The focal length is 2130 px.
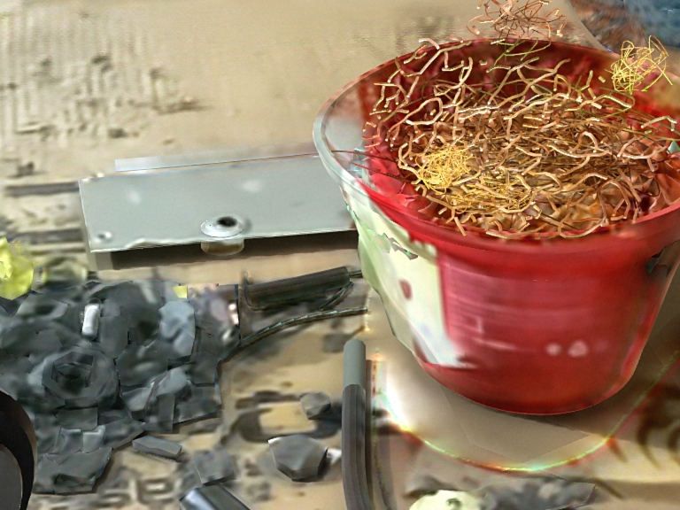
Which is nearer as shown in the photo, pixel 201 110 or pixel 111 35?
pixel 201 110

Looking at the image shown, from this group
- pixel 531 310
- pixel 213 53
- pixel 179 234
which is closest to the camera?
pixel 531 310

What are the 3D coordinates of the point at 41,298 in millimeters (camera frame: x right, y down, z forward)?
(-123, 18, 874)

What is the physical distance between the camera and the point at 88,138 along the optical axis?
1062mm

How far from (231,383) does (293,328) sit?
0.050 m

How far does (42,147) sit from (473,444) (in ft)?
1.092

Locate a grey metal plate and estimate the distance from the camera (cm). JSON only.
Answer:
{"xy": [262, 201], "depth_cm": 97.9}

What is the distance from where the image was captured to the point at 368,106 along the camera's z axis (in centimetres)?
88.1

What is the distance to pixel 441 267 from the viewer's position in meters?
0.791

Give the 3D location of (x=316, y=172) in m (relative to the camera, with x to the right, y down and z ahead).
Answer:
(-0.011, -0.039, 1.006)

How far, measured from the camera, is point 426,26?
3.914 feet

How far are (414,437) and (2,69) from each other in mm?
417

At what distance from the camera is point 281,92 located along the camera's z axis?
1112 millimetres

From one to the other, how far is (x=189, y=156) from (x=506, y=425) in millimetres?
254

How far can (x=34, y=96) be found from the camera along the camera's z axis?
1.107 metres

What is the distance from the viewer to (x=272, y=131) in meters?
1.069

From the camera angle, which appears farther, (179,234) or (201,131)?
(201,131)

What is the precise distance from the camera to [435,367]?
0.846 meters
